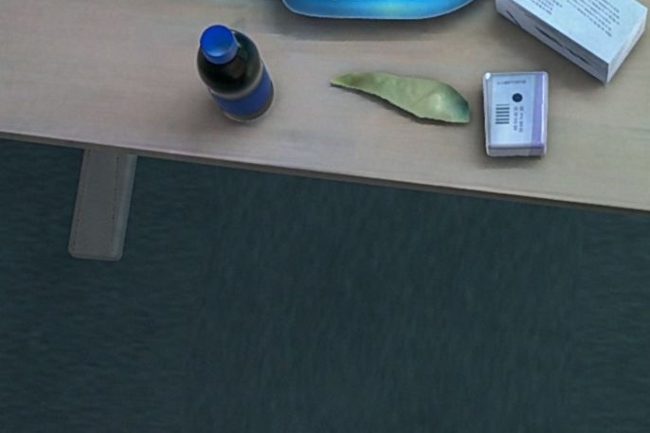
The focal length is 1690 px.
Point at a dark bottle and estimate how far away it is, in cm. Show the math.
Position in the image: (243, 80)
Opposite edges: (210, 92), (263, 63)
Span in pixels = √((263 − 210)² + (92 − 63)²) = 60 px
Actual span ≈ 5.4 cm
Distance from the camera = focal length × actual span / span in pixels = 1690 × 5.4 / 60 = 152.1 cm
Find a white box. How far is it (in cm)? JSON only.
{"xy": [550, 2], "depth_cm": 151.3}
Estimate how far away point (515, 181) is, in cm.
152.5
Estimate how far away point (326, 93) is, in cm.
157.0
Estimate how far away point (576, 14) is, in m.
1.507
